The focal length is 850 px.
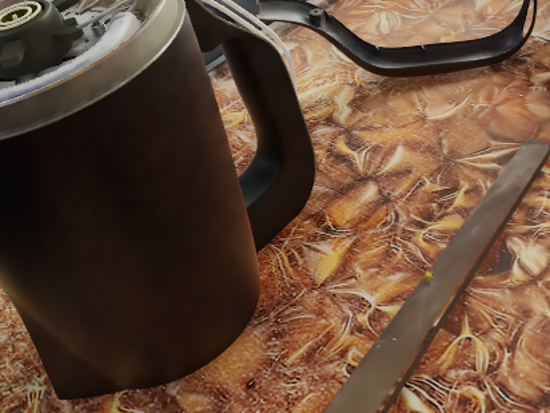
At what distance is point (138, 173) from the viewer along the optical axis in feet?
1.263

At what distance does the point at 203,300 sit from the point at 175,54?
0.133 metres

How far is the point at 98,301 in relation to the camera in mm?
420

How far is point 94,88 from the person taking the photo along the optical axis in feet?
1.176

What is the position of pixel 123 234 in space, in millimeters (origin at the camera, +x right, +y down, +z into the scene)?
(-69, 13, 398)

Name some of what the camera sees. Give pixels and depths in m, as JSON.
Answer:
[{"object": "grey flat steel file", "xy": [507, 191], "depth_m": 0.504}]

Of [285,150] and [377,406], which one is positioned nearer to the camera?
[377,406]

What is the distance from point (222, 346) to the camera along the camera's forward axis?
18.78 inches

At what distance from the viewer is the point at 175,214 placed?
40.9 cm

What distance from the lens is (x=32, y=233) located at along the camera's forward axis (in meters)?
0.388

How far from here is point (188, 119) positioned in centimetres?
40.0

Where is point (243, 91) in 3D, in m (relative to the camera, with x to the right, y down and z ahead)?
(-0.019, -0.069, 0.513)

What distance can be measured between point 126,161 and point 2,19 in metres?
0.095

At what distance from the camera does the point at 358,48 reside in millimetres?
644

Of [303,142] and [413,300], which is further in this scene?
[303,142]

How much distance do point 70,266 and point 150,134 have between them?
2.92 inches

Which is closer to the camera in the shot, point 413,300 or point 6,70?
point 6,70

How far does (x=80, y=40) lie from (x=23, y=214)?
0.297 ft
